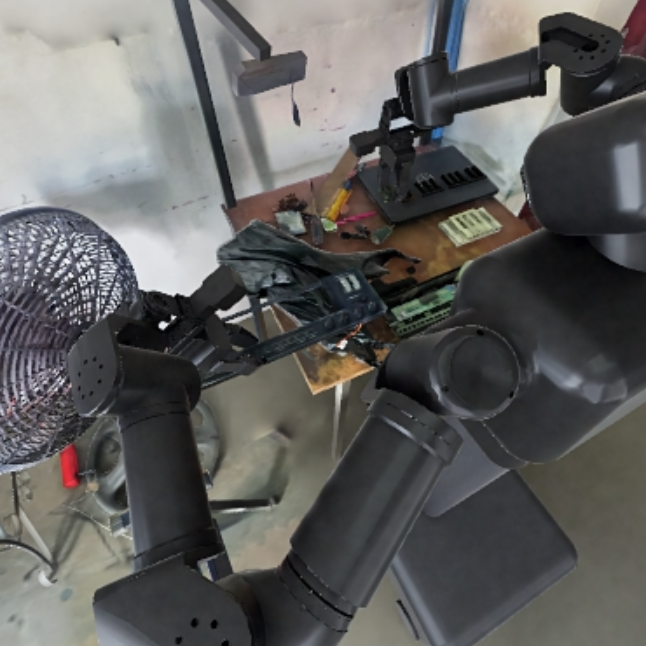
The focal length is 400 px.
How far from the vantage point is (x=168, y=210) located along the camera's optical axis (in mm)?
1194

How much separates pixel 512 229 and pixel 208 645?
1.080m

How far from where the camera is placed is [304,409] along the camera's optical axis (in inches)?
62.48

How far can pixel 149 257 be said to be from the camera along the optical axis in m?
1.295

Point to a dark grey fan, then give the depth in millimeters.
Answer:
(0, 418), 704 millimeters

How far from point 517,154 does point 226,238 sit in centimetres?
94.6

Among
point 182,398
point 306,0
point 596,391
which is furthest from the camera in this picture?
point 306,0

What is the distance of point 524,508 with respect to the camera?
117.5 cm

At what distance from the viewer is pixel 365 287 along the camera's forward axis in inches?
31.62

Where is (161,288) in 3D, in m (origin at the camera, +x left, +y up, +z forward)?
(0.588, 0.128, 1.428)

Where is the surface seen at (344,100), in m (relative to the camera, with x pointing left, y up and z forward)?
(-0.065, 0.689, 1.193)

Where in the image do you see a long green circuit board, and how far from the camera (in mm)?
[449,290], 934 mm

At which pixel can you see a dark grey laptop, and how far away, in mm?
(484, 189), 1122 mm

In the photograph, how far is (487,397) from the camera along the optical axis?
1.186 ft

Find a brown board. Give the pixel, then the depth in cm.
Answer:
(348,158), 122.5 cm

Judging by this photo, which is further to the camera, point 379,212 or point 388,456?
point 379,212

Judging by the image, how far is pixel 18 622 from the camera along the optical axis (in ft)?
4.028

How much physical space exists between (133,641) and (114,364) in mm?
227

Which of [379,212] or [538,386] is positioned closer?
[538,386]

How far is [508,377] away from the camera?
36.7cm

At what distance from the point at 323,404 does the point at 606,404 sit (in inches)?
50.57
